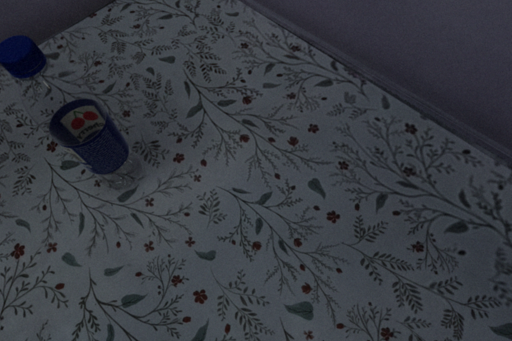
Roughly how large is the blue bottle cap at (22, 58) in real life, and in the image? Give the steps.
Physical size ≈ 3.2 cm
Endpoints: (4, 39), (32, 69)
Size in pixels = √((32 − 4)² + (69 − 39)²) = 41 px
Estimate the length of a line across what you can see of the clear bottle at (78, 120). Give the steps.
Physical size ≈ 6.1 cm
Endpoints: (56, 143), (98, 101)
Size in pixels = √((98 − 56)² + (143 − 101)²) = 59 px
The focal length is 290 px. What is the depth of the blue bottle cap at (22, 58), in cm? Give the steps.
Distance from the camera = focal length × physical size ÷ size in pixels = 290 × 3.2 ÷ 41 = 22.6 cm
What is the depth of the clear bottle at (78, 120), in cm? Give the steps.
Distance from the camera = focal length × physical size ÷ size in pixels = 290 × 6.1 ÷ 59 = 30.0 cm
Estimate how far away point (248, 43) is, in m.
0.546
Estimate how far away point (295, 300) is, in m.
0.352
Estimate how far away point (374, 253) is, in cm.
37.0
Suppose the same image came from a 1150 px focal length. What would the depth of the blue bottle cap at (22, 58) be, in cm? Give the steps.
Distance from the camera = focal length × physical size ÷ size in pixels = 1150 × 3.2 ÷ 41 = 89.8 cm
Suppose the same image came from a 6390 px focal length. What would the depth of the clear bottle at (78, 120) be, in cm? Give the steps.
Distance from the camera = focal length × physical size ÷ size in pixels = 6390 × 6.1 ÷ 59 = 660.7 cm
